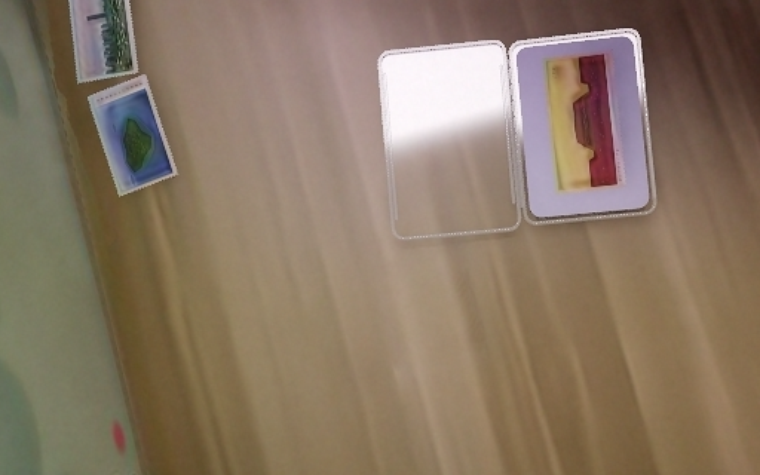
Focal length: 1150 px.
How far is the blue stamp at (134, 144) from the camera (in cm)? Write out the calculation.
Physical span ≈ 5.0 cm
Opposite edges: (116, 86), (148, 185)
Apparent span = √((148 − 116)² + (185 − 86)²) = 104 px
Depth = focal length × physical span / apparent span = 1150 × 5.0 / 104 = 55.3 cm
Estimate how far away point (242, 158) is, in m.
0.53
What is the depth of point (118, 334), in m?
0.53
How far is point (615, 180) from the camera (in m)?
0.49
